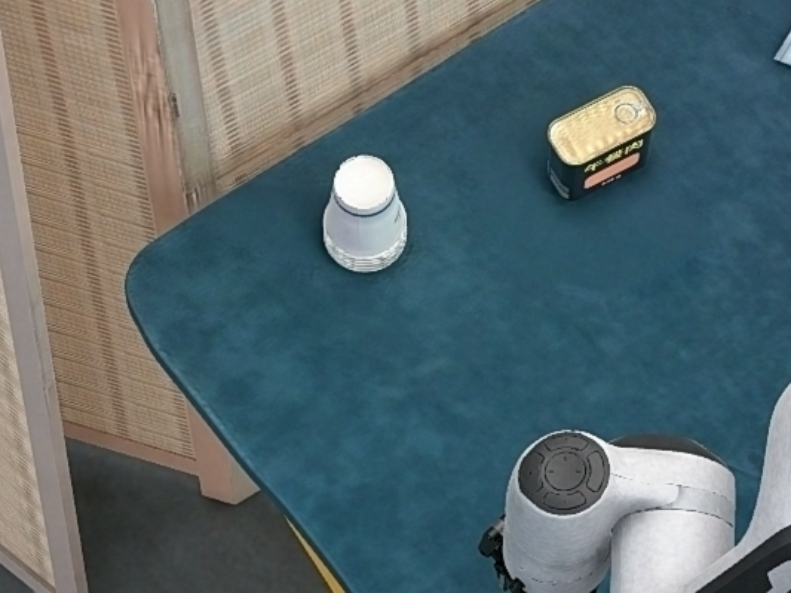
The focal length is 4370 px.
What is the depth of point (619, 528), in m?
3.398
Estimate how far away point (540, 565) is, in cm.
344.1
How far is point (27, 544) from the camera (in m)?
4.441
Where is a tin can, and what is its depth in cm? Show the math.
Location: (622, 117)
Endpoints: (547, 169), (655, 114)
Size in the image = √((655 - 547)² + (169 - 114)²) = 121 px
Actual size ≈ 11.3 cm
Distance from the camera = focal length × actual size / size in the image = 4370 × 11.3 / 121 = 408.1 cm
